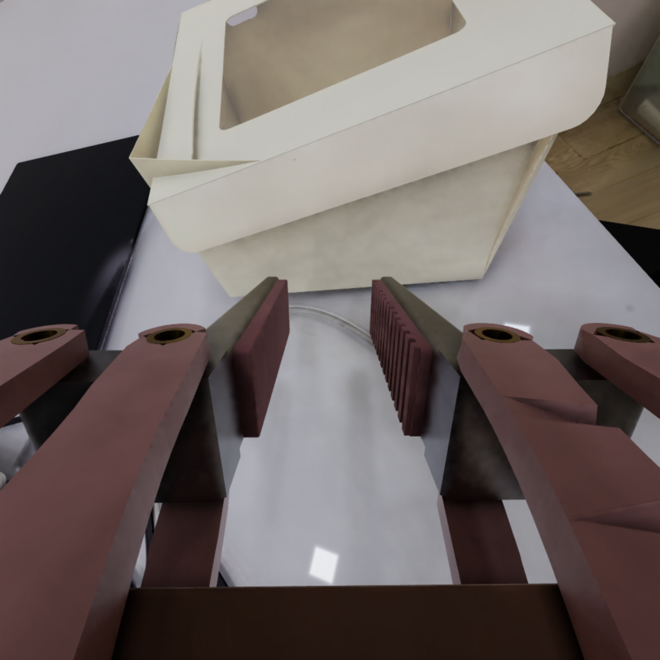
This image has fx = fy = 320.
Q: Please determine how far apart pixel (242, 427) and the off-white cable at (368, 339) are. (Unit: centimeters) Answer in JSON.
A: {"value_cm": 10.1}
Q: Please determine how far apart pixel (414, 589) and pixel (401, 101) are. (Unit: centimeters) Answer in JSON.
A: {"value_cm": 9.8}
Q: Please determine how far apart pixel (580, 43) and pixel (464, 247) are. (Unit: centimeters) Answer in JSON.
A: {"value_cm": 6.7}
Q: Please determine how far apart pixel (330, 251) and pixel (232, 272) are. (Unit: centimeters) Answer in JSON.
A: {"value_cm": 4.9}
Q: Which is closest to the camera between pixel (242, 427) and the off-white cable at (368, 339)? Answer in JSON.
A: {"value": "pixel (242, 427)"}
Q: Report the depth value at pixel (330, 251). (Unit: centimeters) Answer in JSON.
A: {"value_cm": 12.9}
